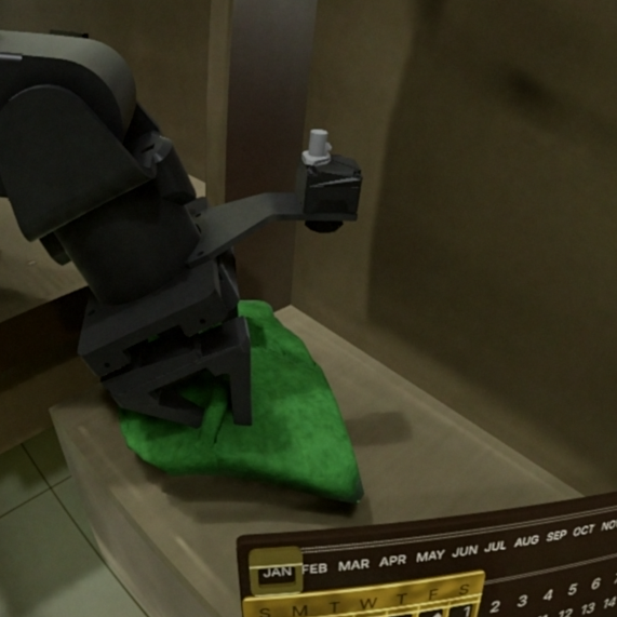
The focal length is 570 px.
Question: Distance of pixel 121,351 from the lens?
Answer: The distance between the lens and pixel 121,351 is 22.3 centimetres.

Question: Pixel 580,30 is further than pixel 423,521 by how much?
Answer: Along the depth axis, pixel 580,30 lies beyond pixel 423,521 by 7.3 centimetres.

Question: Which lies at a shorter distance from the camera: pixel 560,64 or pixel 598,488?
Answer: Weighing pixel 560,64 against pixel 598,488 for camera distance, the nearer is pixel 560,64.

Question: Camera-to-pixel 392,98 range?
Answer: The depth of pixel 392,98 is 35.5 centimetres.

